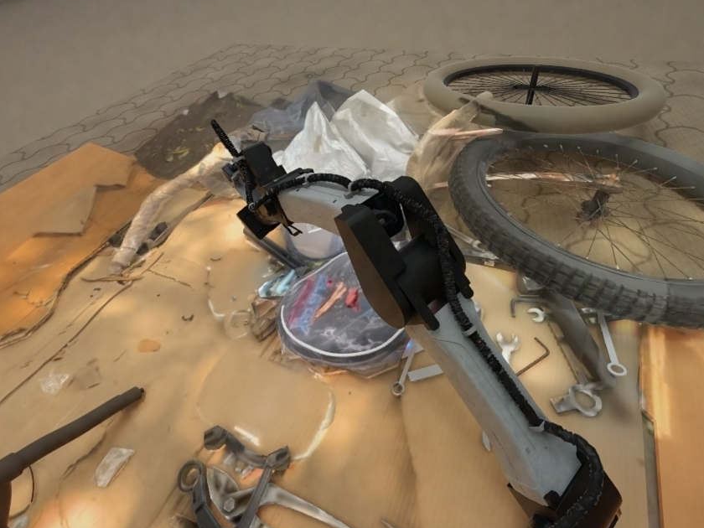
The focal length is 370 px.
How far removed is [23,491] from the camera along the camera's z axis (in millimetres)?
573

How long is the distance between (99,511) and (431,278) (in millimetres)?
553

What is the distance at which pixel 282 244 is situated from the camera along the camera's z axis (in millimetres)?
856

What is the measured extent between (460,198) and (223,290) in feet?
1.697

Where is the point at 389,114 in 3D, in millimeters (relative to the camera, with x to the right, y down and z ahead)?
(96, -392, 914)

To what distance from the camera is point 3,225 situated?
3.299 feet

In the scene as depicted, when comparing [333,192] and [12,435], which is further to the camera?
[12,435]

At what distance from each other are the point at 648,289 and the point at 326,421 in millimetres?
508

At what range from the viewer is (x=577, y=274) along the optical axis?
57.3 cm

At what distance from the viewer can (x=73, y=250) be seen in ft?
2.966

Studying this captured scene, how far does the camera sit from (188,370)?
0.671 m

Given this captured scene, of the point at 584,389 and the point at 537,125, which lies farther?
the point at 537,125

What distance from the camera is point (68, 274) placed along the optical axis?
85.1 cm

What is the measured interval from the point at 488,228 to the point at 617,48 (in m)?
1.435

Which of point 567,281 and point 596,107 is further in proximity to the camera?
point 596,107

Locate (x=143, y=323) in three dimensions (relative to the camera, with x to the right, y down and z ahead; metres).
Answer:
(-0.409, 0.108, 0.747)

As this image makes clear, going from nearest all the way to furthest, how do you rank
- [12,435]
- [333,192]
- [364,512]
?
[333,192] → [364,512] → [12,435]

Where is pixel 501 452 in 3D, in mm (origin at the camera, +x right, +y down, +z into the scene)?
(146, 178, 393)

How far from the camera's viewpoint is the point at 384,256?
344 millimetres

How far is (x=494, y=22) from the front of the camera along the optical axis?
1.825 meters

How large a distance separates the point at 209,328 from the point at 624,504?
0.662 meters

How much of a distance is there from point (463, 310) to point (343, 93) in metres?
1.089

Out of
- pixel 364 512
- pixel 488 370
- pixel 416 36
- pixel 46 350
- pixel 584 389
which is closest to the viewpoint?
pixel 488 370
